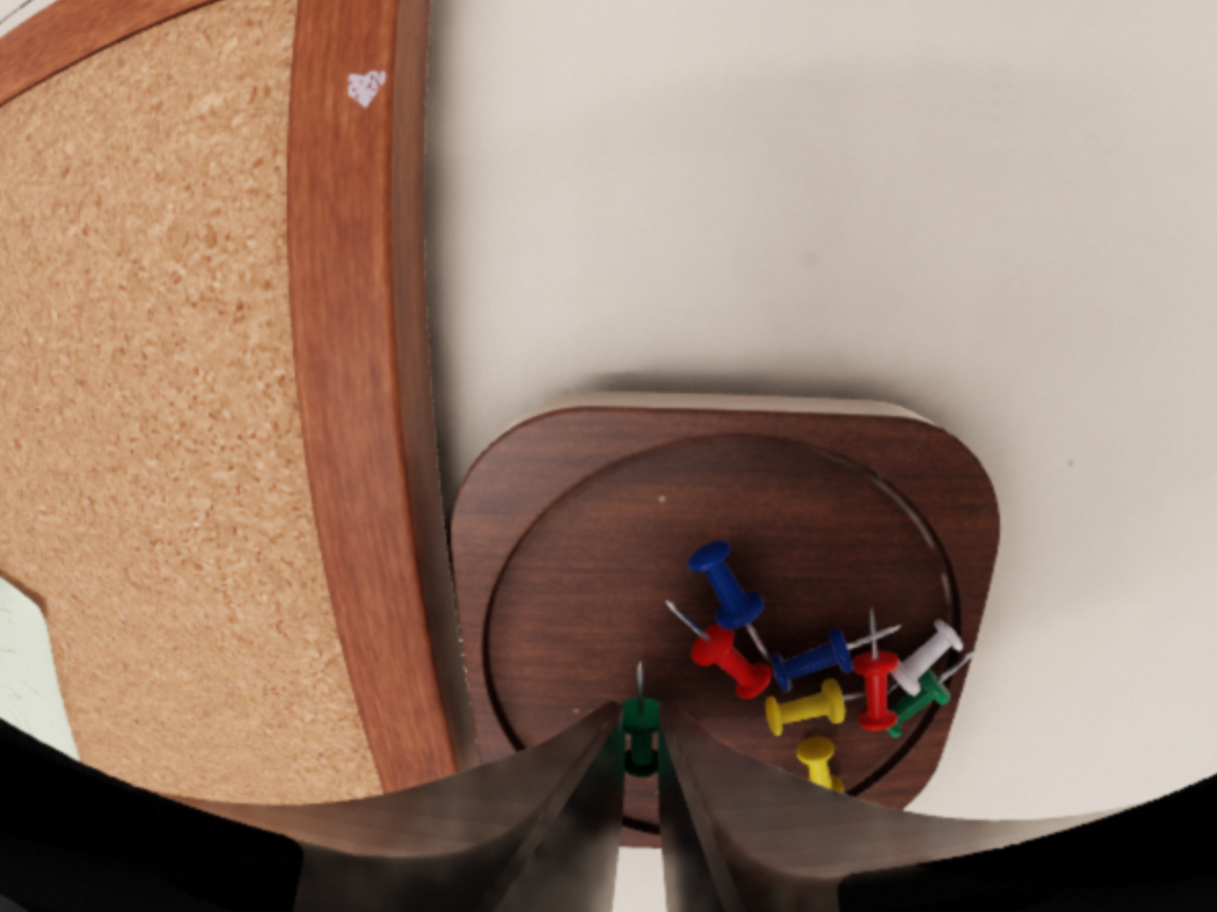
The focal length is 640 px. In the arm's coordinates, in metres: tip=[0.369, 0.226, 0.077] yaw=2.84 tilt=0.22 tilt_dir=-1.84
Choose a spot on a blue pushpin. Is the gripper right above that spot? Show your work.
Blue pushpin: pixel (714, 558)
Where the gripper would land: (639, 699)
Offset right in the image: about 0.011 m
Offset up in the image: about 0.031 m
Image right, in the arm's axes = (cos(yaw), sin(yaw)) = (cos(2.84), sin(2.84)) = (-0.955, 0.297)
Image up, in the arm's axes = (-sin(yaw), cos(yaw)) = (-0.297, -0.955)
Move = offset right * image right + offset up * image up = 0.011 * (-0.955, 0.297) + 0.031 * (-0.297, -0.955) = (-0.020, -0.026) m
Goal = tip + move = (0.369, 0.226) + (-0.020, -0.026) = (0.349, 0.200) m
Length of the move = sqrt((-0.020)^2 + (-0.026)^2) = 0.033 m
Lined up (within 0.02 m)? 0.033 >= 0.02, so no
